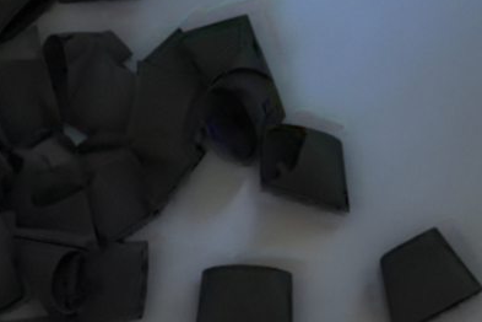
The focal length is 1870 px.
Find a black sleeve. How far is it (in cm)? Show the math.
Position in the image: (264, 305)
Opposite edges: (197, 306), (292, 306)
Size in pixels = 292 − 197 = 95 px
Physical size ≈ 4.1 cm
Distance from the camera = focal length × physical size ÷ size in pixels = 1870 × 4.1 ÷ 95 = 80.7 cm
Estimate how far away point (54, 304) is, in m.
0.795
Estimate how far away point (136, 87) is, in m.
0.852
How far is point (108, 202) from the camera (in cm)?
83.2
